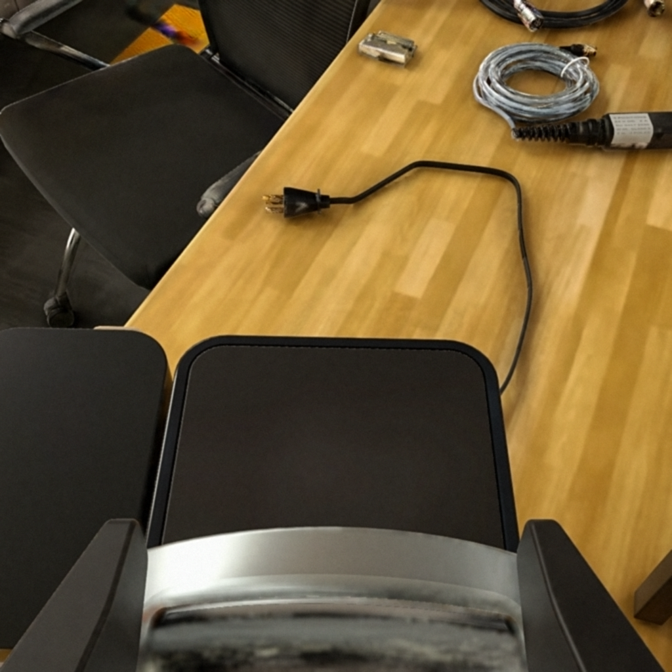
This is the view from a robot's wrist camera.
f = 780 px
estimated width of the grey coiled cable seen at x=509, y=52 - 5.5 inches
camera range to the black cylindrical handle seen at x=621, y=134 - 32.7 inches
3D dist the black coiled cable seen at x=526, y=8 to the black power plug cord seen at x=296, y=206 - 17.8 inches
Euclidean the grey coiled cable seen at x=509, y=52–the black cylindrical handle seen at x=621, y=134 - 7.1 inches
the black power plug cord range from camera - 30.2 inches
